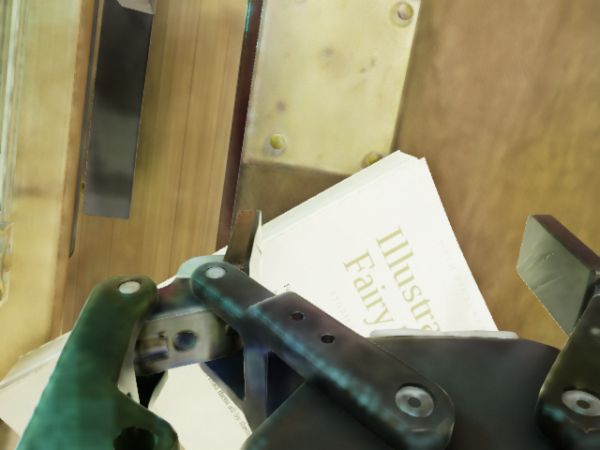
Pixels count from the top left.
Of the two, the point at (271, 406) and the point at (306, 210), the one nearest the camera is the point at (271, 406).
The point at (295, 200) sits 22.3 cm from the camera.
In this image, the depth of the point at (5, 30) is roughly 17.6 cm.
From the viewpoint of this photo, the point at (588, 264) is 12.6 cm away.
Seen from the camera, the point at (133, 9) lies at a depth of 75.2 cm.
